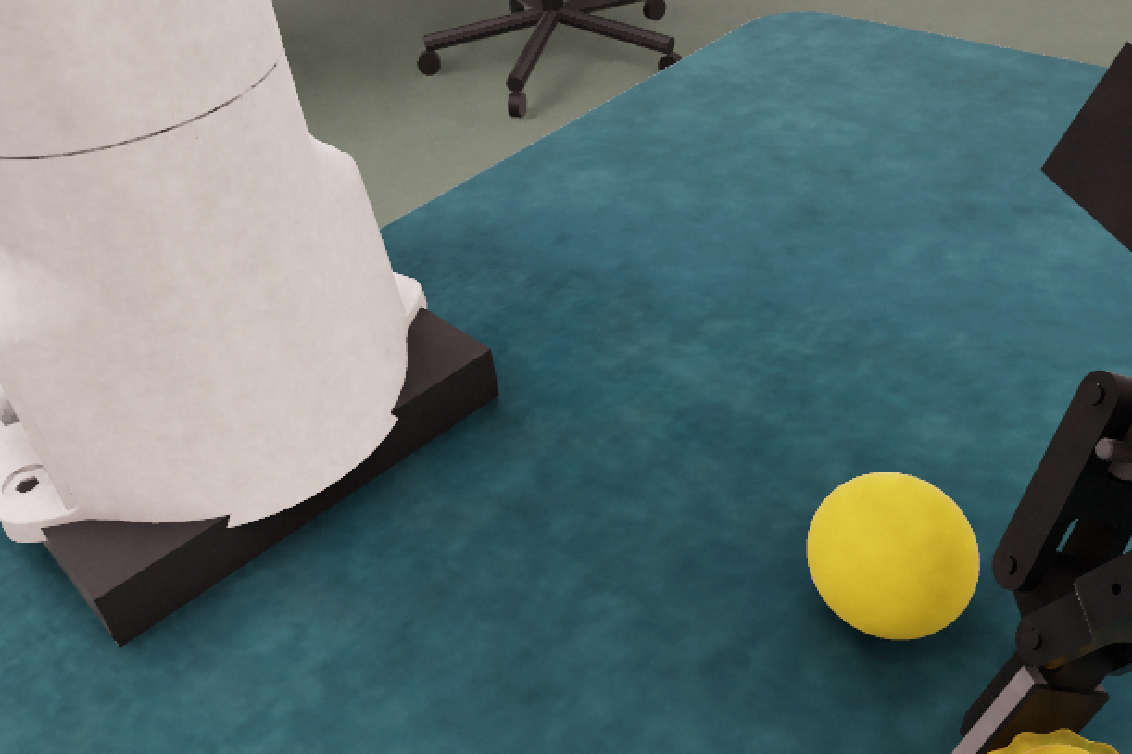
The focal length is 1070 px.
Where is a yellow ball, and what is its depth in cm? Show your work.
Position in the image: (877, 556)
Opposite edges: (835, 612), (950, 498)
Size in the image = √((950 − 835)² + (612 − 498)²) = 162 px
True size ≈ 4.8 cm
Depth = focal length × true size / size in the image = 1070 × 4.8 / 162 = 31.7 cm
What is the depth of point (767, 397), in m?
0.427
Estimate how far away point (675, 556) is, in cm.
36.7
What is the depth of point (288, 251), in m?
0.354
